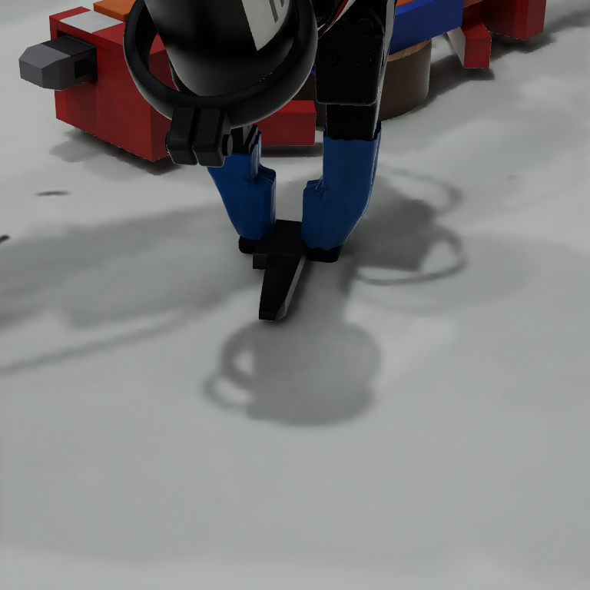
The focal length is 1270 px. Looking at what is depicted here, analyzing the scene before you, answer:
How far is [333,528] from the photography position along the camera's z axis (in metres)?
0.311

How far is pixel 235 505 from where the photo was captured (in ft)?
1.043

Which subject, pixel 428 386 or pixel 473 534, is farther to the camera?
pixel 428 386

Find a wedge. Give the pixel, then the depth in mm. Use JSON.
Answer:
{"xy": [270, 256], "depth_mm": 411}

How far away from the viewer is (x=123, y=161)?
48.4 centimetres

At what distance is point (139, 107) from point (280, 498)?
7.61 inches

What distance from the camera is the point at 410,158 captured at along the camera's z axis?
491 mm

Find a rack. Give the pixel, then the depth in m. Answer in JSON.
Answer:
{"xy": [66, 53], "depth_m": 0.464}

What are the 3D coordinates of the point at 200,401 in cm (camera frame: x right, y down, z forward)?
(-2.6, 3.0, 35.5)

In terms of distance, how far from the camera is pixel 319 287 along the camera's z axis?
16.06 inches

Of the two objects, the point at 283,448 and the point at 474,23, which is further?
the point at 474,23

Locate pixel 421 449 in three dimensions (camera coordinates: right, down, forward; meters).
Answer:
(0.034, 0.041, 0.338)

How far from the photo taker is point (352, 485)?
32.5 centimetres

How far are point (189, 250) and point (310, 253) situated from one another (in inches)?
1.61

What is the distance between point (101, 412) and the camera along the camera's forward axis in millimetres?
350

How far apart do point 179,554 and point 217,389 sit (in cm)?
6.7

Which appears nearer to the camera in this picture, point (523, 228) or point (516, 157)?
point (523, 228)

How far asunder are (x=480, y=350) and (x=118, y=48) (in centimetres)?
17.7

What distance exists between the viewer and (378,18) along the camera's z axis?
0.364 m
